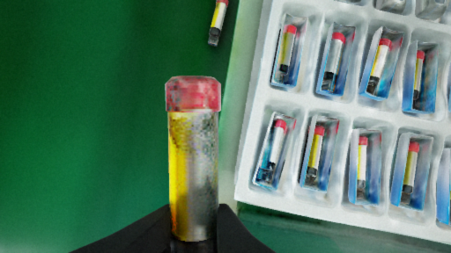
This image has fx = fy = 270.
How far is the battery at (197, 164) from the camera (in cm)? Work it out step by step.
Real size ≈ 1.5 cm
Edge pixels: (169, 164), (218, 164)
Size in the image = 218 − 169 = 49 px
Distance = focal length × real size ÷ size in the image = 270 × 1.5 ÷ 49 = 8.3 cm
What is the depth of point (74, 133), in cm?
36.2
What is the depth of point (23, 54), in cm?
37.5
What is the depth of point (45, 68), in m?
0.373
